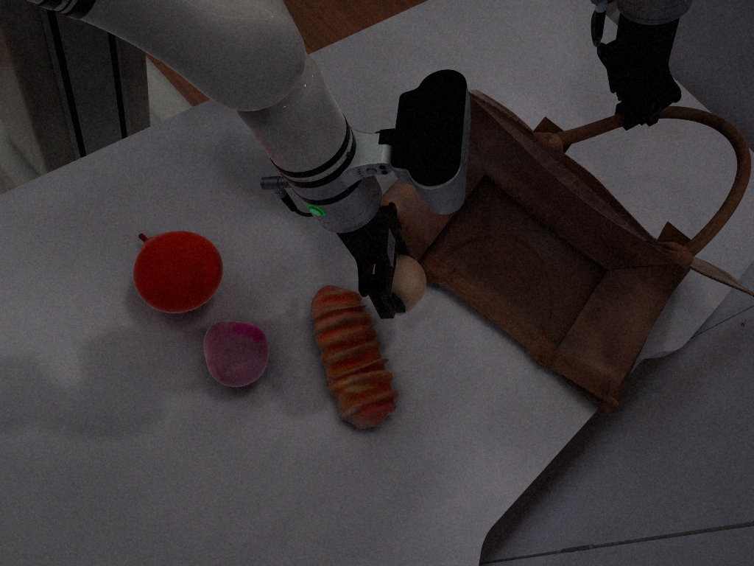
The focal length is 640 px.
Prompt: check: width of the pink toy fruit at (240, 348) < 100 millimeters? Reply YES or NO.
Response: YES

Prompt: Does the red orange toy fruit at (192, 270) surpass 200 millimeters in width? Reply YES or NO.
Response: NO

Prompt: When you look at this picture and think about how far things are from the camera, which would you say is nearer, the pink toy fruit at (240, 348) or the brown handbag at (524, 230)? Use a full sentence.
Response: Of the pink toy fruit at (240, 348) and the brown handbag at (524, 230), nearest the camera position is the pink toy fruit.

